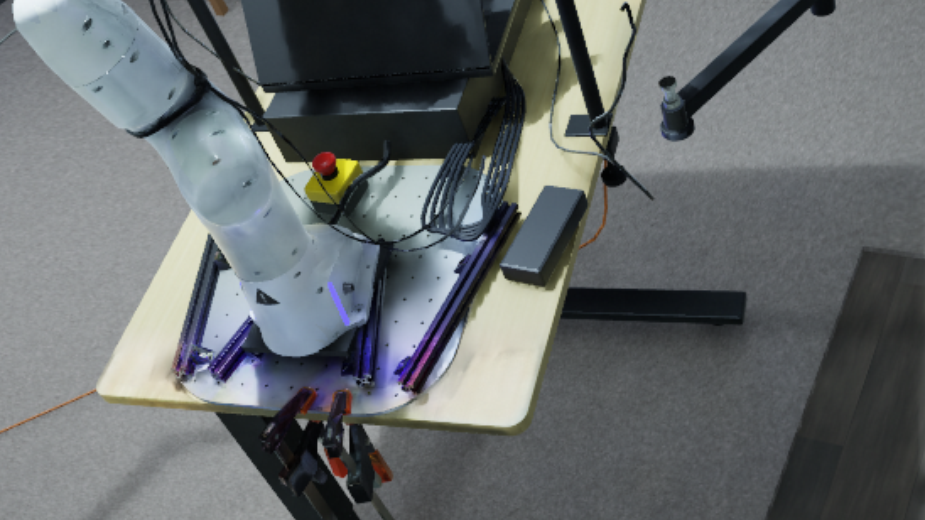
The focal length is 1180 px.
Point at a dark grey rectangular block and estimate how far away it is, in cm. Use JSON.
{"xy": [532, 264], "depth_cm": 161.0}
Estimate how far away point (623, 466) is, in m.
2.64
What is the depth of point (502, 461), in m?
2.76
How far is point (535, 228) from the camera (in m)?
1.65
